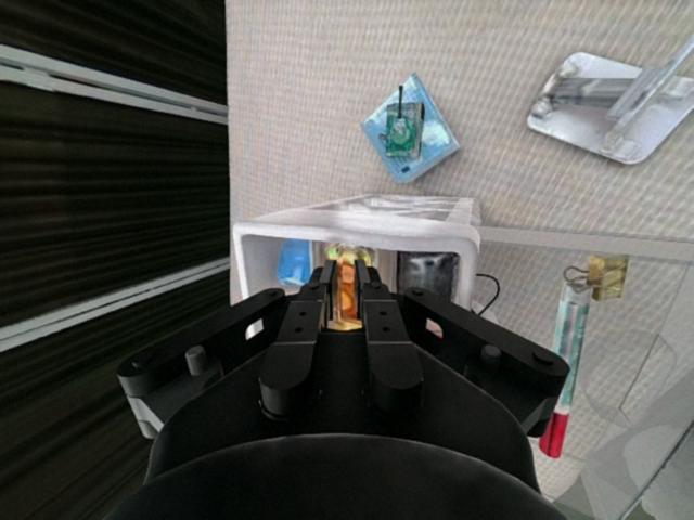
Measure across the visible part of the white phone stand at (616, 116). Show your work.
Actual size ~ 9.6 cm
Opposite edges: (607, 58), (624, 163)
Size in pixels = sqrt((624 - 607)**2 + (163 - 58)**2) = 106 px
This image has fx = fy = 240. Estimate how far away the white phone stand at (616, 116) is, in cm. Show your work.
Distance from the camera = focal length * actual size / size in pixels = 240 * 9.6 / 106 = 21.7 cm
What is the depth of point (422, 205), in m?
0.245
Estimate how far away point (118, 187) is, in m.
0.633
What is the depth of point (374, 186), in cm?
36.0
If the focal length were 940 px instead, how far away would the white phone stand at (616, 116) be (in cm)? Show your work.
Distance from the camera = focal length * actual size / size in pixels = 940 * 9.6 / 106 = 85.1 cm
